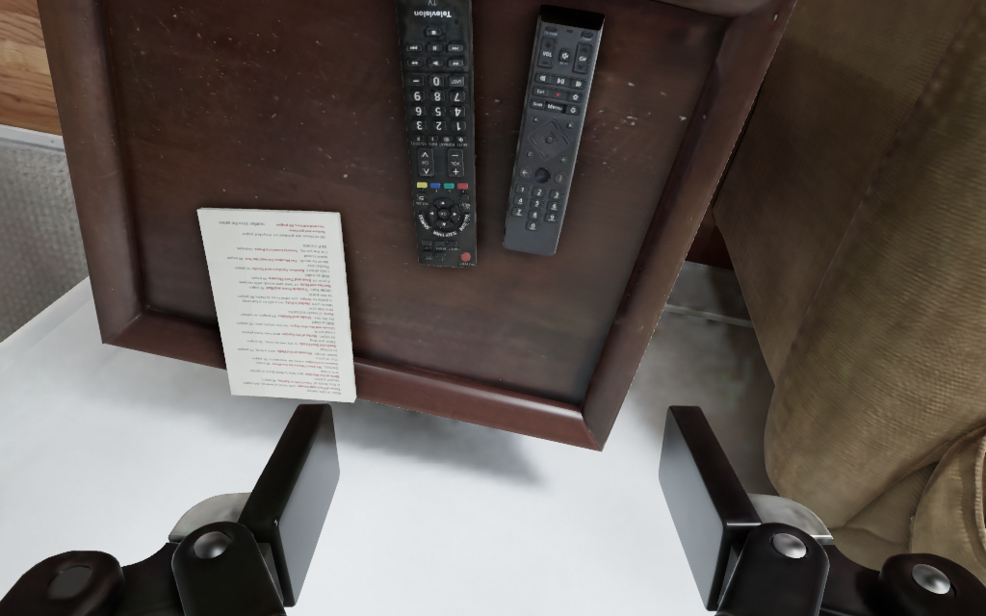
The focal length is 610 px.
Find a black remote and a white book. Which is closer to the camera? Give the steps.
Black remote: pixel (446, 85), depth ≈ 43.7 cm
White book: pixel (295, 275), depth ≈ 54.7 cm
Compare the depths: 43.7 < 54.7
Closer to the camera: black remote
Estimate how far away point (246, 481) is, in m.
0.637
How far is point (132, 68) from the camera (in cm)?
47.6
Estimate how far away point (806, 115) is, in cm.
81.8
